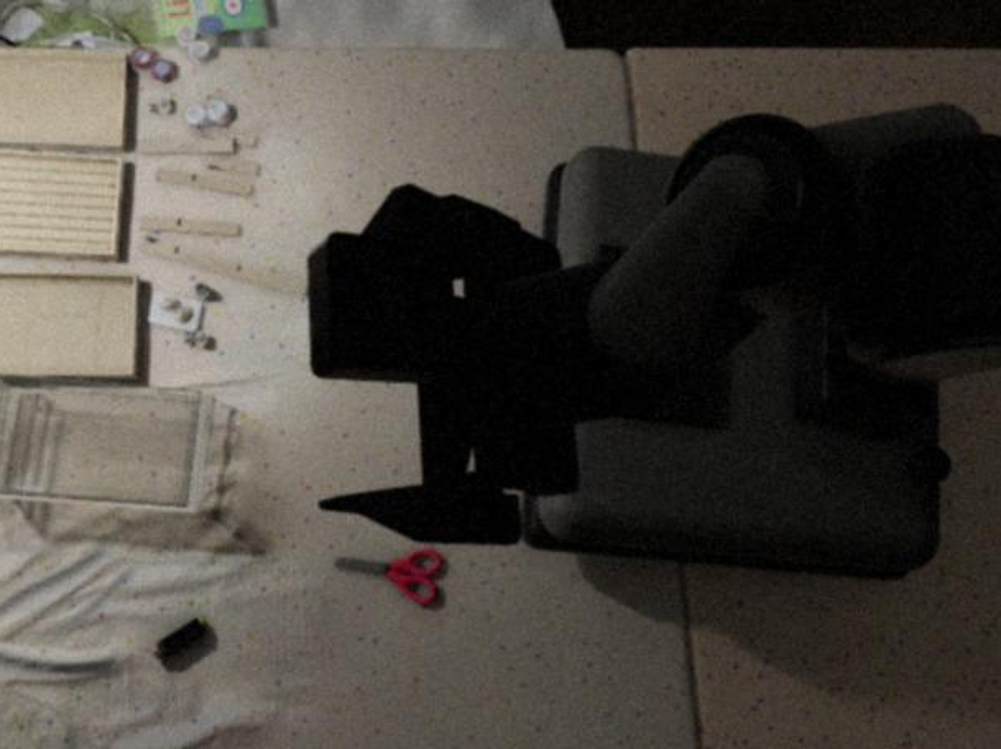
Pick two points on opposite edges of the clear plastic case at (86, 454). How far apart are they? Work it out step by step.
True span: about 14.1 cm
Edge pixels: (82, 504), (93, 381)
Apparent span = sqrt((93 - 82)^2 + (504 - 381)^2) = 123 px
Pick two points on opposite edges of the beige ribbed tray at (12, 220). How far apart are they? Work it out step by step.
True span: about 13.5 cm
Edge pixels: (19, 255), (26, 151)
Apparent span = sqrt((26 - 19)^2 + (255 - 151)^2) = 104 px
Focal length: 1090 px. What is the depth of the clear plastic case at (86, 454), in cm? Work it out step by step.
Distance = focal length * true span / apparent span = 1090 * 14.1 / 123 = 125.0 cm
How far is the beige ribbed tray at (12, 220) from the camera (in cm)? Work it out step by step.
Distance = focal length * true span / apparent span = 1090 * 13.5 / 104 = 141.5 cm
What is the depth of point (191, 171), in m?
1.404
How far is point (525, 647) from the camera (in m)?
1.348
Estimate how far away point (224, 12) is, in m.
1.504
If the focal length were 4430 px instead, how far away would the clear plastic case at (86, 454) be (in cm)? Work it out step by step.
Distance = focal length * true span / apparent span = 4430 * 14.1 / 123 = 507.8 cm
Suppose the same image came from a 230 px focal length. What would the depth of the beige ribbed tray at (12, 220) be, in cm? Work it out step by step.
Distance = focal length * true span / apparent span = 230 * 13.5 / 104 = 29.9 cm
